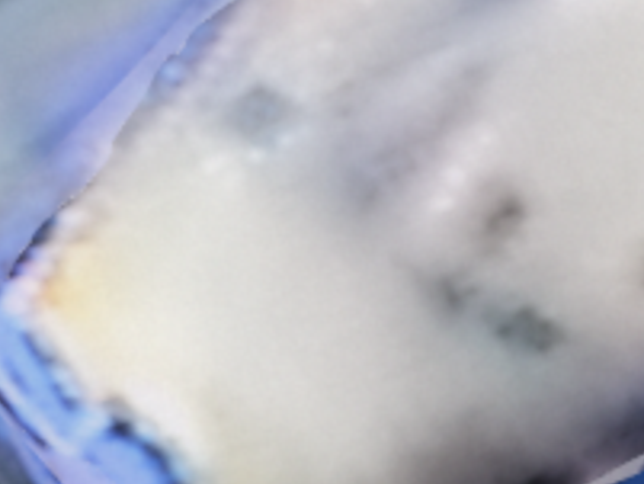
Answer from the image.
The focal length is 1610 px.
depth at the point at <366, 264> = 16 centimeters
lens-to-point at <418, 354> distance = 17 centimeters
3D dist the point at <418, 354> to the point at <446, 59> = 3 centimeters
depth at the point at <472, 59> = 16 centimeters
